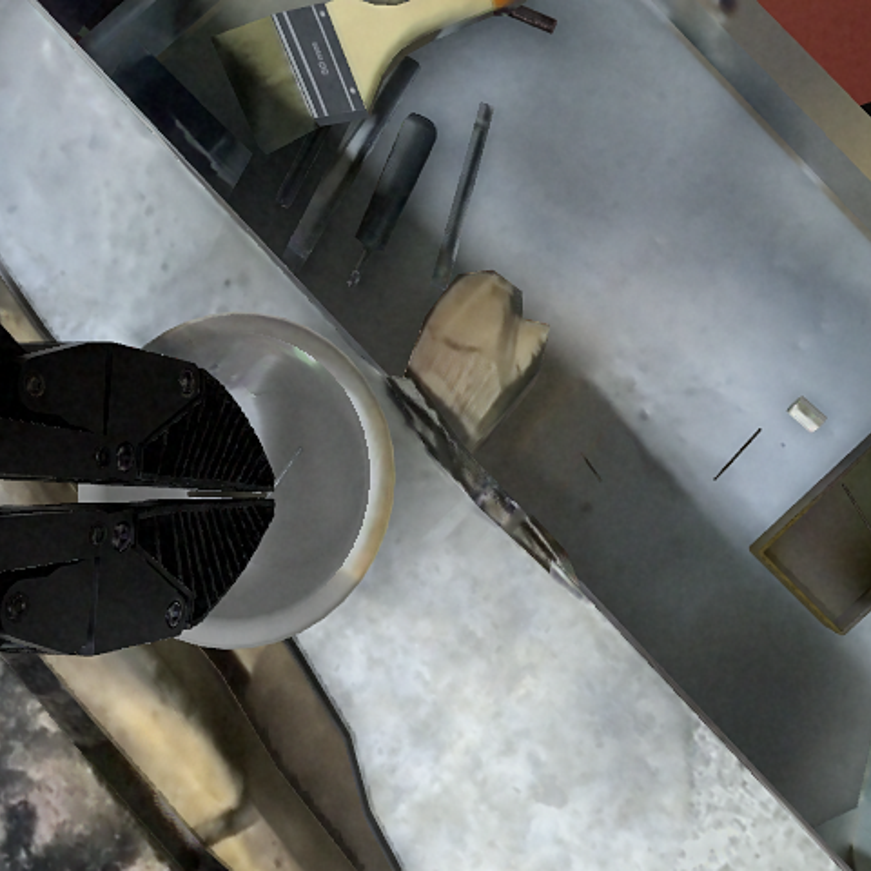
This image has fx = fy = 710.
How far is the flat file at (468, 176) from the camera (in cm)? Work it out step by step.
Physical span ~ 12.4 cm
Opposite edges: (438, 288), (488, 105)
Span in the image = sqrt((488 - 438)**2 + (288 - 105)**2) = 190 px
Depth = focal length * physical span / span in the image = 710 * 12.4 / 190 = 46.3 cm
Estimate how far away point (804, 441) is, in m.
0.428
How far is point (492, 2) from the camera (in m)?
0.446
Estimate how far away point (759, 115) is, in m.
0.443
